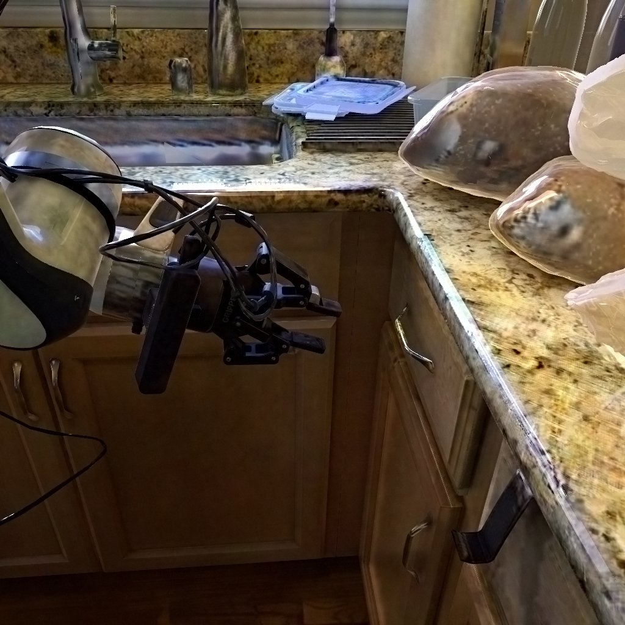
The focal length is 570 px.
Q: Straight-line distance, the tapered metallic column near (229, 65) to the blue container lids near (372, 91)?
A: I get 29.5 centimeters.
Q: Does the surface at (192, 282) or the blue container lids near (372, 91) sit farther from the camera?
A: It's the blue container lids near (372, 91).
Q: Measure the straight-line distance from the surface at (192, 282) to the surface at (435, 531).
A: About 36.5 centimeters.
